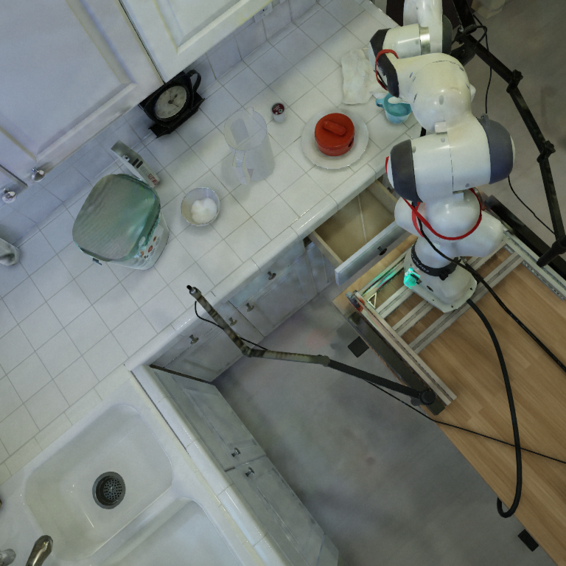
depth of the green-lidded container seen at <125, 237>
1.39 m
How wide does the red lidded container seen at <337, 141> measure?
0.12 m
Find the depth of the bowl.
1.61 m
How wide is the green-lidded container seen at <125, 237>?
0.28 m
How wide does the bowl measure?
0.12 m
